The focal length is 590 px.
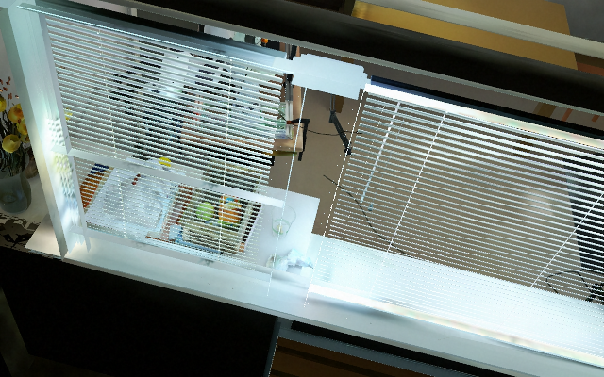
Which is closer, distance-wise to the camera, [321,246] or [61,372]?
[321,246]

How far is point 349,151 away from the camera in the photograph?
8.913ft

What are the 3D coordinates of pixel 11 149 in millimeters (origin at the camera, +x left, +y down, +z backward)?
(838, -113, -1718)

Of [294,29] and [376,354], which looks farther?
[376,354]

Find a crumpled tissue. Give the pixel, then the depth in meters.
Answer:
(277,265), 2.004 meters

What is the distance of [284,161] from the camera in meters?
3.95

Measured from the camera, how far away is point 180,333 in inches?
90.95

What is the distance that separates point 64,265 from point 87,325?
41.3 centimetres

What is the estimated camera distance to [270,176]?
12.597 ft

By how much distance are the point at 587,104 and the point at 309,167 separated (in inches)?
112.52

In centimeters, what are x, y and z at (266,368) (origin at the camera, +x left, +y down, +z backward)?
(14.1, 71.8, -237.5)

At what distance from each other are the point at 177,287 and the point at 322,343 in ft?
1.96

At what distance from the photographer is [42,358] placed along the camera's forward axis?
9.265ft

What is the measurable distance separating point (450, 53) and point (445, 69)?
2.36 inches

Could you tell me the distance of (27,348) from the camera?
2695 millimetres

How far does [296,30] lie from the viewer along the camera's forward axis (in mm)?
1161

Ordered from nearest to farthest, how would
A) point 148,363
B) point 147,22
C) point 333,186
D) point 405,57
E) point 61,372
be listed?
point 405,57 → point 147,22 → point 148,363 → point 61,372 → point 333,186

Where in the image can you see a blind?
[195,86]

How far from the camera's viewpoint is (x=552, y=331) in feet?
7.51
